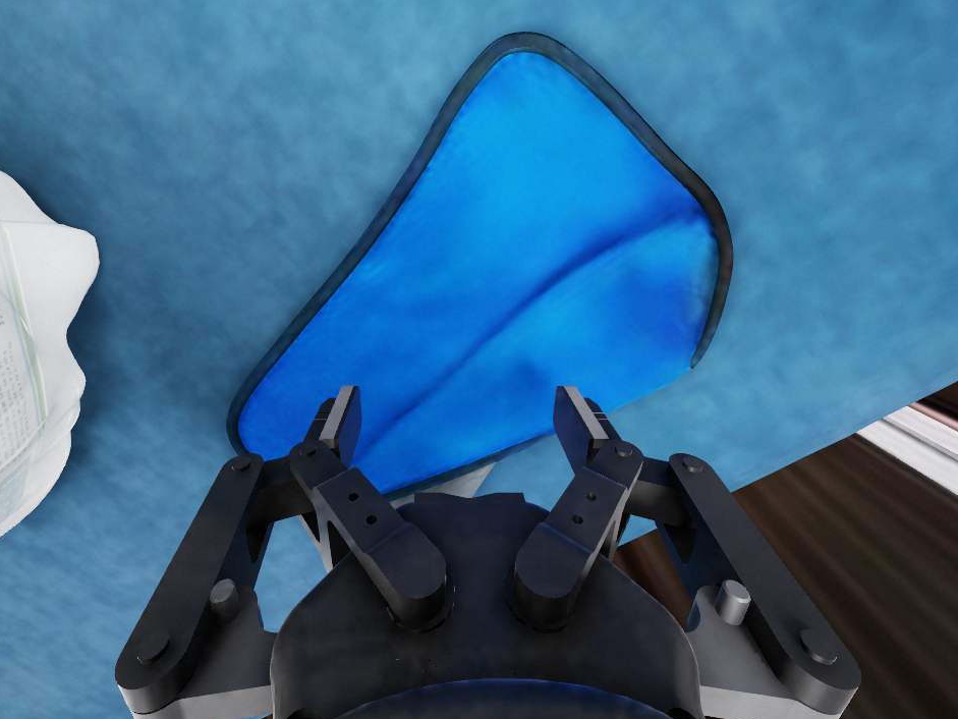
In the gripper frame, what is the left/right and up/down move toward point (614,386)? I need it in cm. 9.5 centimeters right and 2.3 centimeters down.
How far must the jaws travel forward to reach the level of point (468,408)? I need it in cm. ~4.3 centimeters.
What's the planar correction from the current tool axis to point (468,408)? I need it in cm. 1.0 centimeters right and 3.6 centimeters down.
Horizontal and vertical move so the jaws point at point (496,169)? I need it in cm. 2.0 centimeters right and 9.7 centimeters up.
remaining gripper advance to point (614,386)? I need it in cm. ~4.5 centimeters.
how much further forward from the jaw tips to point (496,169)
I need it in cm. ~4.8 centimeters.
